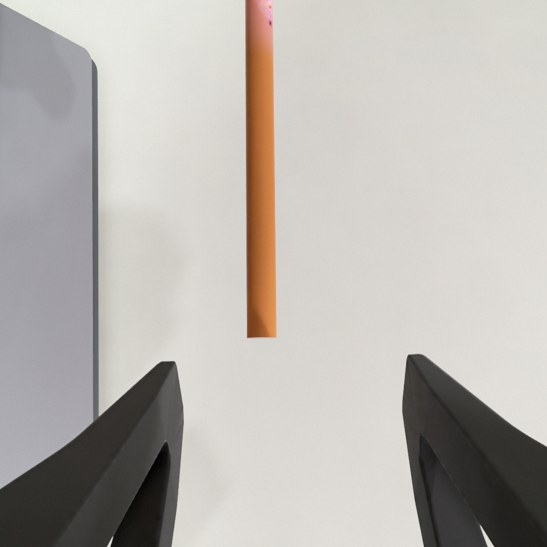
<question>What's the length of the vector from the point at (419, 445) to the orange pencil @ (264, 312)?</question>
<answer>2.2 in</answer>
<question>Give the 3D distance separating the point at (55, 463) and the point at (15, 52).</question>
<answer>11.9 in</answer>
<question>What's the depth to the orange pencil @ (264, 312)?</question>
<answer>5.8 in</answer>
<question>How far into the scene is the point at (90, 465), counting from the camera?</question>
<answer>2.9 in</answer>
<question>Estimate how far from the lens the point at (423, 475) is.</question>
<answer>4.0 in</answer>
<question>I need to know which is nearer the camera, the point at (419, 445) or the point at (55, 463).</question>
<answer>the point at (55, 463)</answer>
